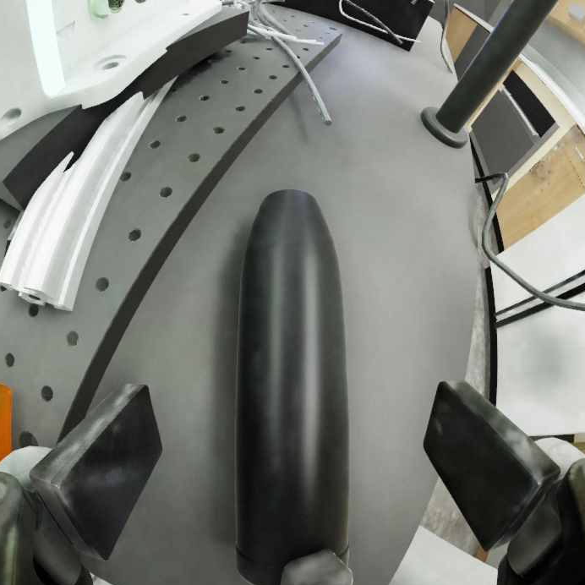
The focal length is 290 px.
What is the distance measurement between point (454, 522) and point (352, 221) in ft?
4.64

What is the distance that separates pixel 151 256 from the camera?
108 millimetres

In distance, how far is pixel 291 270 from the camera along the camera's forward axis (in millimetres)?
93

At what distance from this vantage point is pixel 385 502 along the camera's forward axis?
107 millimetres

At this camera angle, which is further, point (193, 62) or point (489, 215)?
point (489, 215)

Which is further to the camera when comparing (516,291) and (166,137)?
(516,291)

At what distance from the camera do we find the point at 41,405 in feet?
0.25

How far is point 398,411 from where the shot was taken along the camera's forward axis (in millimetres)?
124

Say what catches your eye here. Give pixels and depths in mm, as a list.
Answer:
- black cylinder (297, 515): 67 mm

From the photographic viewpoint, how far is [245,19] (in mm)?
146

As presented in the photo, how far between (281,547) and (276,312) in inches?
2.90

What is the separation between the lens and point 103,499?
3.4 centimetres

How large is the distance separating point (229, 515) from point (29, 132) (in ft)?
0.58

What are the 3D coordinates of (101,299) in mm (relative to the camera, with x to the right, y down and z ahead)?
(-75, 3, 97)

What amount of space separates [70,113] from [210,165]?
0.235 feet

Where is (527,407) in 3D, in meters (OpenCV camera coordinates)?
(0.906, 0.445, 0.807)

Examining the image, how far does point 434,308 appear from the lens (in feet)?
0.48

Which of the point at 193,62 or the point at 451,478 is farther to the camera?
the point at 193,62
